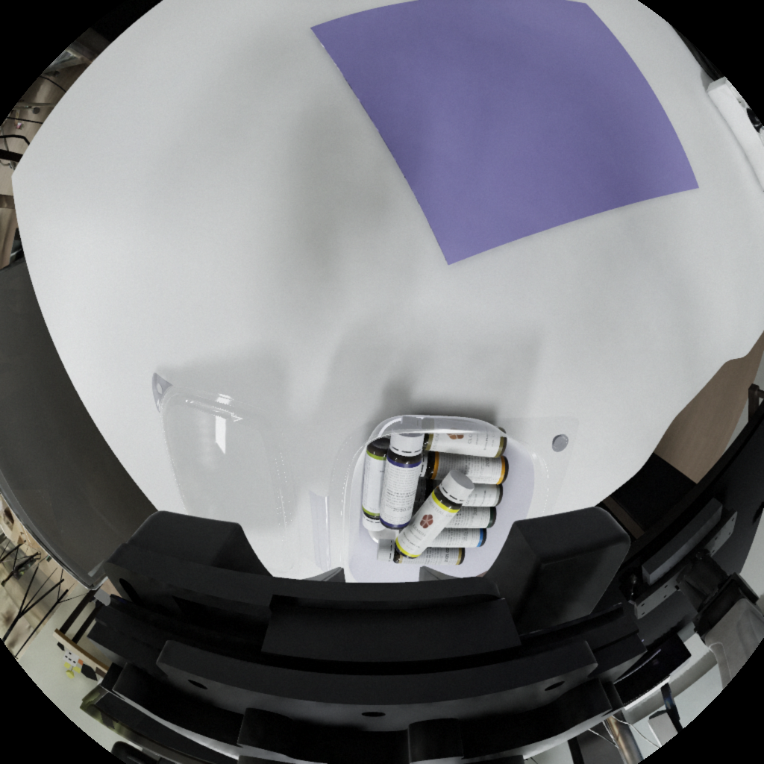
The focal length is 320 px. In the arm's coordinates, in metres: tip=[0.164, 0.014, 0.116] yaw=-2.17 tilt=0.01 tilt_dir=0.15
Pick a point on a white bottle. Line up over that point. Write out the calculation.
White bottle: pixel (406, 480)
Spot straight below the gripper: (382, 480)
Gap right in the picture ≈ 0.016 m
Gap up in the picture ≈ 0.012 m
Picture right, in the arm's axes = (cos(yaw), sin(yaw)) = (cos(-2.17), sin(-2.17)) = (-0.564, -0.826)
Picture up, in the arm's axes = (-sin(yaw), cos(yaw)) = (0.826, -0.564)
Move = gap right × picture right + gap up × picture up = 0.016 × (-0.564, -0.826) + 0.012 × (0.826, -0.564) = (0.001, -0.020) m
Target = tip + move = (0.164, 0.014) + (0.001, -0.020) = (0.165, -0.006) m
Distance to move = √(0.001² + (-0.020)²) = 0.02002 m
Already lined up (within 0.02 m)? 0.02002 ≥ 0.02, so no
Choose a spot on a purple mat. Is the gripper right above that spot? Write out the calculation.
Purple mat: pixel (547, 136)
Spot straight below the gripper: (382, 480)
Gap right in the picture ≈ 0.135 m
Gap up in the picture ≈ 0.269 m
Picture right, in the arm's axes = (cos(yaw), sin(yaw)) = (cos(-2.17), sin(-2.17)) = (-0.564, -0.826)
Picture up, in the arm's axes = (-sin(yaw), cos(yaw)) = (0.826, -0.564)
Move = gap right × picture right + gap up × picture up = 0.135 × (-0.564, -0.826) + 0.269 × (0.826, -0.564) = (0.146, -0.263) m
Target = tip + move = (0.164, 0.014) + (0.146, -0.263) = (0.310, -0.249) m
Distance to move = √(0.146² + (-0.263)²) = 0.301 m
Lined up (within 0.02 m)? 0.301 ≥ 0.02, so no
